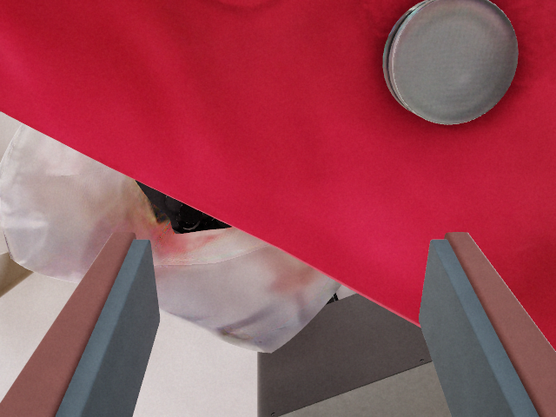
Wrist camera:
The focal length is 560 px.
> depth from camera for point column 56, row 414
Measure in inches. Leave out the unit.
2.6
> Going by depth from the camera, is point column 56, row 343 the nearer one relative to the grey disc @ column 441, row 39?
yes
> How far from the grey disc @ column 441, row 39 is point column 56, row 414 in inches? Leave out the unit.
4.9
> Tell me if point column 467, row 49 is nearer to the camera than 10 in.
yes
> I want to know how far point column 369, row 404 is from the camera. Measure in inches. Leave out the unit.
23.6
> Where along the depth axis is point column 96, row 362, counting from the camera in inches? Leave out the unit.
2.9
> what's the real distance point column 96, row 362 to point column 429, row 43
Measure in inches. Leave out the unit.
4.4
